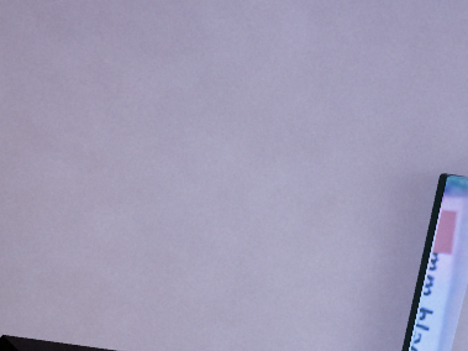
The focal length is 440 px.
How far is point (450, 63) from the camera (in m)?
0.174
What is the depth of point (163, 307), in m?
0.212
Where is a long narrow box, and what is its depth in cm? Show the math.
Position in the image: (461, 230)
Opposite edges: (413, 296), (461, 306)
Size in pixels = sqrt((461 - 413)**2 + (306 - 296)**2) = 49 px
Physical size ~ 1.9 cm
Depth = focal length * physical size / size in pixels = 440 * 1.9 / 49 = 17.1 cm
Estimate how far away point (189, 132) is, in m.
0.191
